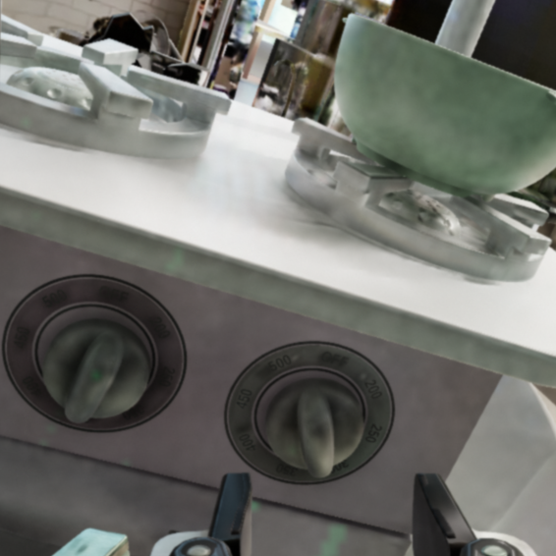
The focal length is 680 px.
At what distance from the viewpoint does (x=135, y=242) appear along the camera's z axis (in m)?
0.203

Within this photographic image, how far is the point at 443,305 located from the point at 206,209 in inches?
3.51

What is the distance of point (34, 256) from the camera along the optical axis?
209 millimetres

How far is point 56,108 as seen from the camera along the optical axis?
246 millimetres

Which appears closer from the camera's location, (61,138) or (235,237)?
(235,237)

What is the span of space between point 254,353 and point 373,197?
0.303 ft

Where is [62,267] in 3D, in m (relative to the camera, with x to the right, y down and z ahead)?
(-0.067, -0.003, 0.211)

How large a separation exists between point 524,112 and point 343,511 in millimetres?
167

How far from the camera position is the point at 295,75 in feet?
6.174

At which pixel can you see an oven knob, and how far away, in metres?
(335, 422), 0.226 metres

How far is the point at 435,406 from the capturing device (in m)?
0.237

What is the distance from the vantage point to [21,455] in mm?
237

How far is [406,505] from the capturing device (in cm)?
25.4

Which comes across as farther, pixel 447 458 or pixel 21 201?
pixel 447 458

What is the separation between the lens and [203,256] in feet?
0.675

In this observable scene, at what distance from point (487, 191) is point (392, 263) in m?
0.070

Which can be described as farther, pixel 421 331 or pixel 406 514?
pixel 406 514

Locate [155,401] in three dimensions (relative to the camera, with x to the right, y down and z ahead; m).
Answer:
(-0.041, 0.042, 0.231)

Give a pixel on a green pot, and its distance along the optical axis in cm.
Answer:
(480, 129), 26.2 cm
